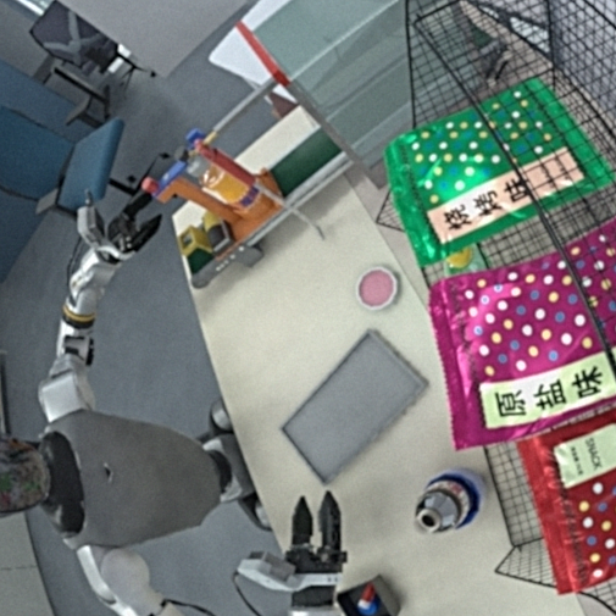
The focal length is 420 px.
**Question:** What's the distance to the surface at (x=416, y=179) from the camera position in cm? Tell me briefly.
**Answer:** 40.2cm or so.

**Question:** How far from the drip tray at (x=339, y=405) is the surface at (x=297, y=250) in cm? Tell me briefly.
**Answer:** About 28.3cm.

**Question:** Work out how far the surface at (x=419, y=493) is from the surface at (x=275, y=594). [cm] Tell me briefly.
**Answer:** 133.5cm

**Question:** How far does the camera sit from the drip tray at (x=339, y=405) in cm? Tell me briefly.
**Answer:** Close to 63.4cm.

**Question:** How long would a straight line from the surface at (x=504, y=171) to the surface at (x=497, y=548) be in cm? Tell me briefly.
**Answer:** It comes to 48.0cm.

